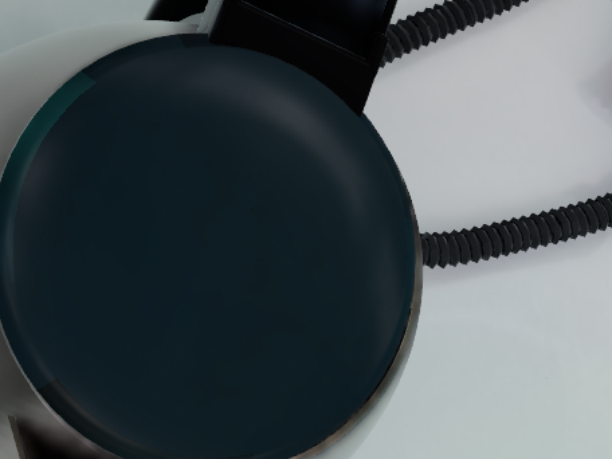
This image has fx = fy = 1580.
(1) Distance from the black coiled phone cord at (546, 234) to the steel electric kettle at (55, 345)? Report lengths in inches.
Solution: They're about 11.8 inches apart.
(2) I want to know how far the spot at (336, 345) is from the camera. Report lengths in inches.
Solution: Maybe 13.4 inches.
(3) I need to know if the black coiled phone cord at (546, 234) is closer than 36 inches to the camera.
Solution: Yes
